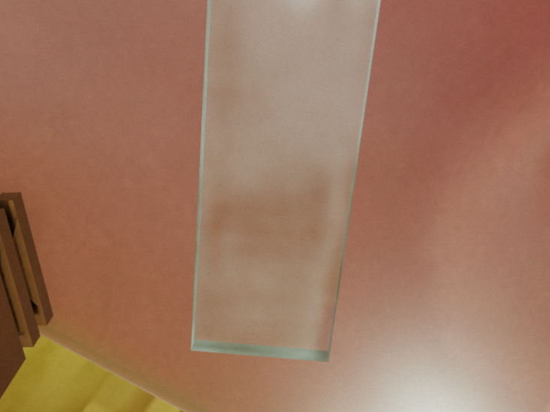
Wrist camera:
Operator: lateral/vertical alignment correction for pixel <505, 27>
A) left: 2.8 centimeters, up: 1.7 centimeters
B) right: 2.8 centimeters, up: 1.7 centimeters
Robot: B
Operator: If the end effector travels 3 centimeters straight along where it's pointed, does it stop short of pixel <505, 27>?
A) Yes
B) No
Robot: A
